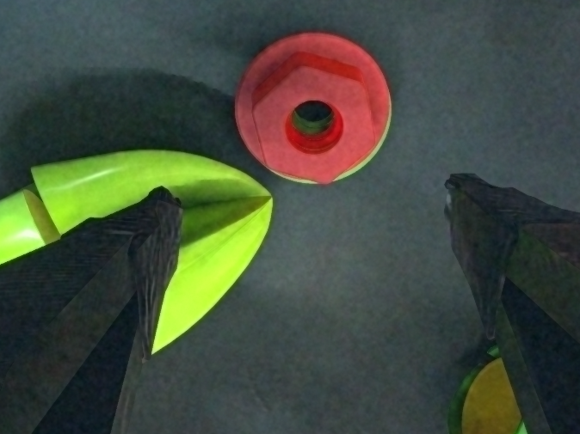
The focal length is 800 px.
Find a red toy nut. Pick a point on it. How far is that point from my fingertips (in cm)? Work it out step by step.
Where the fingertips would meet: at (314, 196), depth ≈ 15.2 cm
Red toy nut: at (330, 76), depth ≈ 16.4 cm
Forward = object depth - fingertip depth = 16.4 - 15.2 = 1.2 cm
Right of the fingertips ≈ 0.4 cm
Down from the fingertips ≈ -2.5 cm
Distance = sqrt(forward^2 + right^2 + down^2) = sqrt(1.2^2 + 0.4^2 + (-2.5)^2) = 2.8 cm
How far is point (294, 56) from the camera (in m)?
0.17
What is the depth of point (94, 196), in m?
0.17
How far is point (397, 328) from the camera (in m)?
0.22
